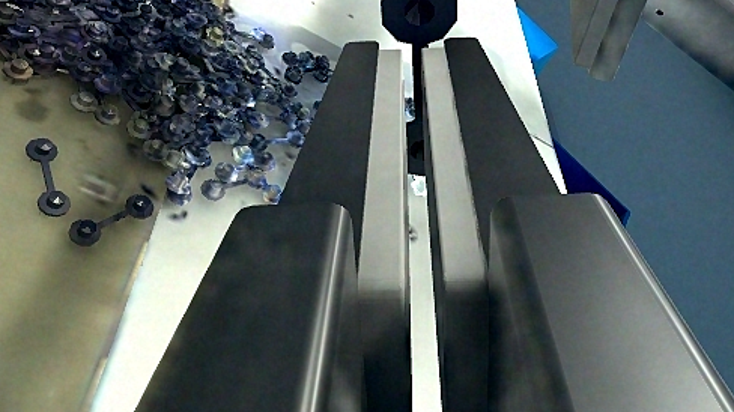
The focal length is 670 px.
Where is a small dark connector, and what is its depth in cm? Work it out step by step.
Location: (78, 230)
Endpoints: (70, 240), (151, 199)
Size in pixels = √((151 - 70)² + (240 - 199)²) = 91 px
Real size ≈ 3.0 cm
Depth = focal length · real size / size in pixels = 670 · 3.0 / 91 = 22.1 cm
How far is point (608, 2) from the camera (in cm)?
10.8
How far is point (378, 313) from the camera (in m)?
0.044
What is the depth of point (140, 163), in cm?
25.6
